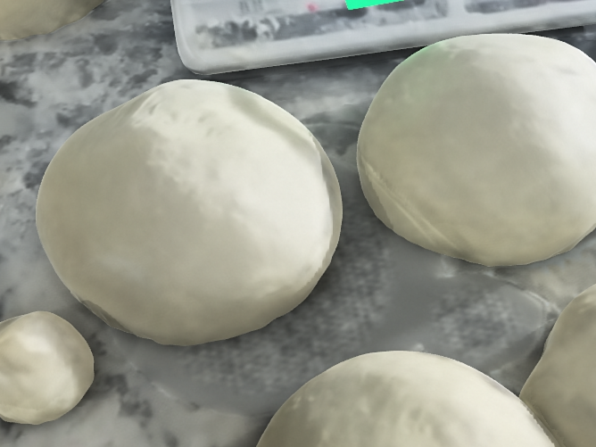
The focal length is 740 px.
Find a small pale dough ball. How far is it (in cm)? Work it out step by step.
Position in the image: (31, 389)
Endpoints: (14, 316), (49, 421)
Apparent size = sqrt((49 - 14)^2 + (421 - 316)^2) = 111 px
Real size ≈ 5.8 cm
Distance from the camera = focal length * real size / apparent size = 740 * 5.8 / 111 = 38.7 cm
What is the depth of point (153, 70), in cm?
52.6
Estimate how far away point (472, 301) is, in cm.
43.0
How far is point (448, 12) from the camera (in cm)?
51.3
